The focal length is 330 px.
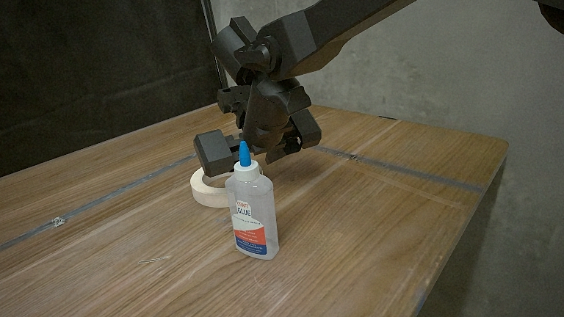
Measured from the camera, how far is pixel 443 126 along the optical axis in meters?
0.708

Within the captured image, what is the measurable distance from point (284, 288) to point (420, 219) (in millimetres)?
209

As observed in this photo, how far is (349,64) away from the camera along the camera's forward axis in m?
0.803

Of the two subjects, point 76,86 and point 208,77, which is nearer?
point 76,86

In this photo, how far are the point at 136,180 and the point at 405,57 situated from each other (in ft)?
1.948

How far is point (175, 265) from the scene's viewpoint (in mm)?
398

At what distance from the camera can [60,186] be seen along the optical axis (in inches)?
23.53

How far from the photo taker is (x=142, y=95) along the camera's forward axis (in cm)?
85.8

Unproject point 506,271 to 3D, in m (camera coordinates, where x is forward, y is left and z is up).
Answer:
(0.734, -0.496, -0.249)

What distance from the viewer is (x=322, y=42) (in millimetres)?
296

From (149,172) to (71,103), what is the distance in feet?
0.929

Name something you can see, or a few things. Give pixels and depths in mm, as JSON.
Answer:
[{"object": "glue bottle", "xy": [249, 220], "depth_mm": 372}]

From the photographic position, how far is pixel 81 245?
17.48 inches

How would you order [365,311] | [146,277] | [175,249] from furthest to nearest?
[175,249]
[146,277]
[365,311]

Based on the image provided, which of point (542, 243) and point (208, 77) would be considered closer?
point (542, 243)

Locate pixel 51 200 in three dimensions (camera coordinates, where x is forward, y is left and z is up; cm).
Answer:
(55.4, 38.6, -7.0)

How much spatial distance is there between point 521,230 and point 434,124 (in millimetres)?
278

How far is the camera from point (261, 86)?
14.87 inches
